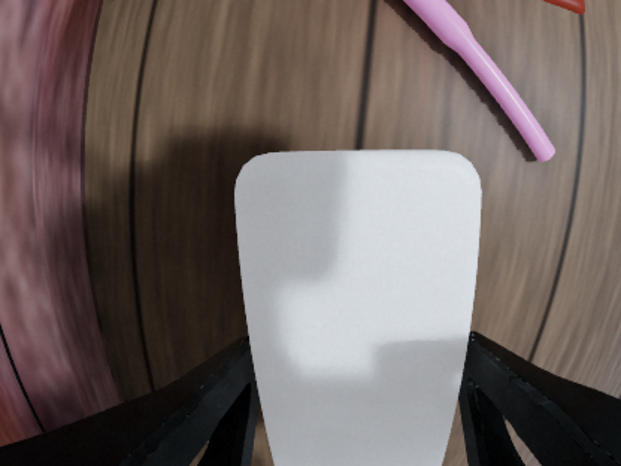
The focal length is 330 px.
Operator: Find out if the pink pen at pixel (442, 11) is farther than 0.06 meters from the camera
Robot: Yes
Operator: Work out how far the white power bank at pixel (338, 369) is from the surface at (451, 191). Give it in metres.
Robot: 0.053
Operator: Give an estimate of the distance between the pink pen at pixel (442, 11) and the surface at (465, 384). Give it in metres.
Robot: 0.116
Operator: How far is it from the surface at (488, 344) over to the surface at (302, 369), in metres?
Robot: 0.049
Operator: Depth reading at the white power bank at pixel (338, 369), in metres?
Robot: 0.083
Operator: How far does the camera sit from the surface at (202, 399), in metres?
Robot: 0.056
